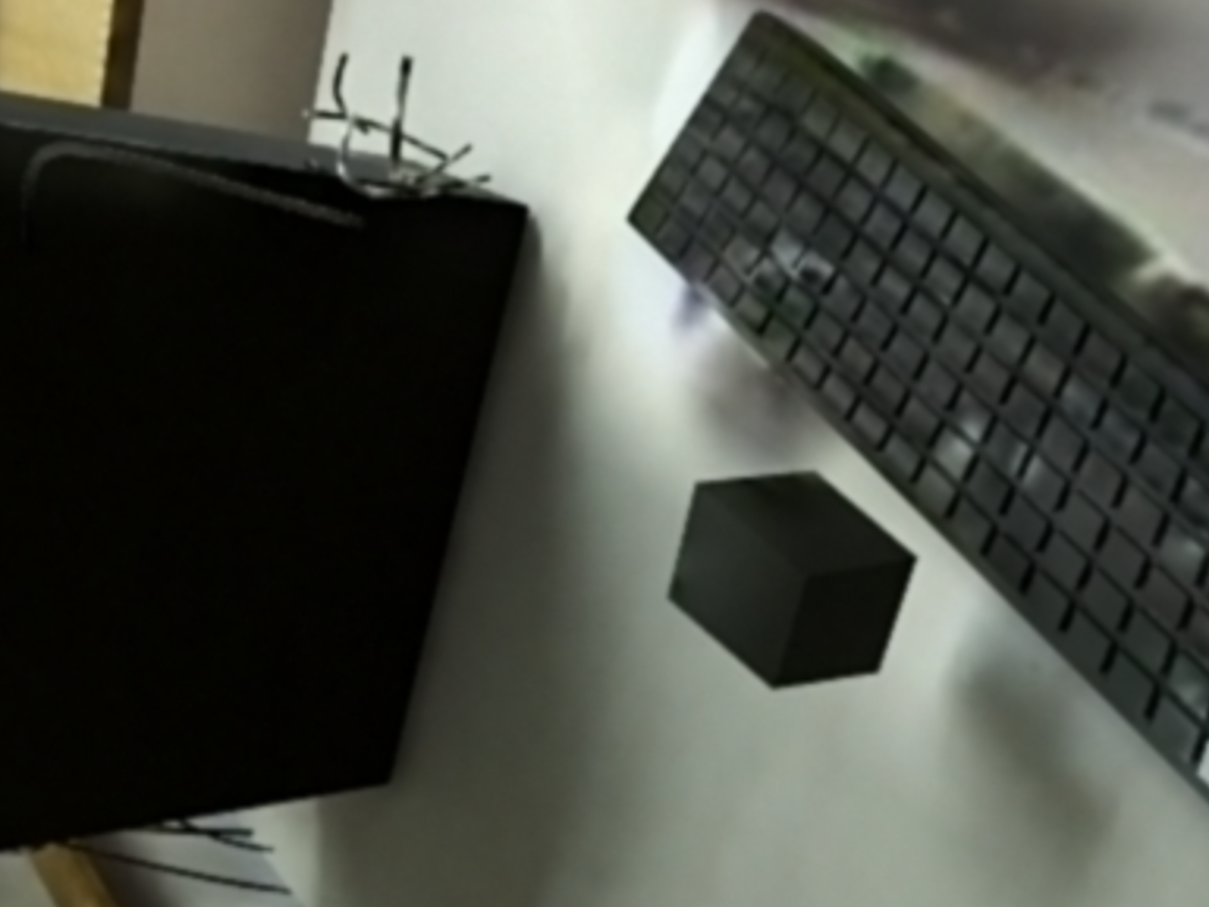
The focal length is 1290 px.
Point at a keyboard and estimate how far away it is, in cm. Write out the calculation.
Pixel: (956, 365)
Opposite edges: (976, 571), (1189, 358)
Size in pixels = √((1189 - 976)² + (571 - 358)²) = 301 px
Actual size ≈ 12.3 cm
Depth = focal length × actual size / size in pixels = 1290 × 12.3 / 301 = 52.7 cm
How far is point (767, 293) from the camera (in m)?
0.664
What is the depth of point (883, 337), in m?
0.610
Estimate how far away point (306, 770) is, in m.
0.967
